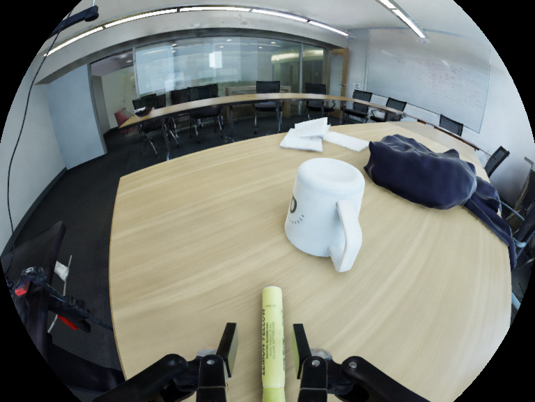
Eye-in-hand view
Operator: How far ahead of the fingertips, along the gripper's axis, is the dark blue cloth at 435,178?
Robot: 15.0 cm more.
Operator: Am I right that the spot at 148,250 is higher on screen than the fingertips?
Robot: Yes.
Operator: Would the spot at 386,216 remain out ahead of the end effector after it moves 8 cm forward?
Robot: yes
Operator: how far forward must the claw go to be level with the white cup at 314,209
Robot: 6.8 cm forward.
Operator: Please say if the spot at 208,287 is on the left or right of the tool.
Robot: The spot at 208,287? left.
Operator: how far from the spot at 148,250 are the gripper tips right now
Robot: It's 18.7 cm.
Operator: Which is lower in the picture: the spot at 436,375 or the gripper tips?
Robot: The spot at 436,375 is lower in the picture.
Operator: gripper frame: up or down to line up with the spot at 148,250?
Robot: It's up.
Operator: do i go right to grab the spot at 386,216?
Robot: yes
